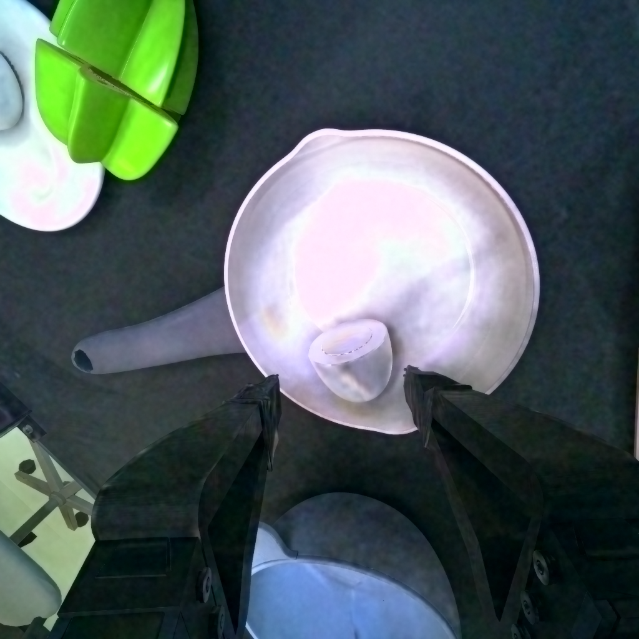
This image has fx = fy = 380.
**Question:** Has pixel (46, 60) got more than 0.061m of space between it and the camera?
**Answer:** yep

**Question:** Pixel (358, 337) vs pixel (258, 476): is the first one nearer the camera?
**Answer:** nope

**Question:** How far is pixel (143, 198) from where the picture was taken, in metres?
**Answer:** ~0.184m

**Question:** how far away is pixel (580, 76) from the camera in this shot
I need it in metres.
**Answer:** ~0.124m

